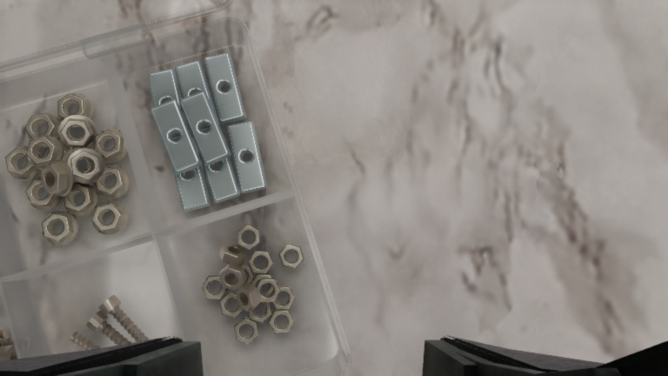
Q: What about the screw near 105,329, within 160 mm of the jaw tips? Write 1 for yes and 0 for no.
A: 1
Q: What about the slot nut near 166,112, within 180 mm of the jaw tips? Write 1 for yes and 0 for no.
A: 1
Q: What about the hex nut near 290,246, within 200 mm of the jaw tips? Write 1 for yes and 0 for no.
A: 1
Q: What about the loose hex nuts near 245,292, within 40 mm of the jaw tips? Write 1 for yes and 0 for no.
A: 0
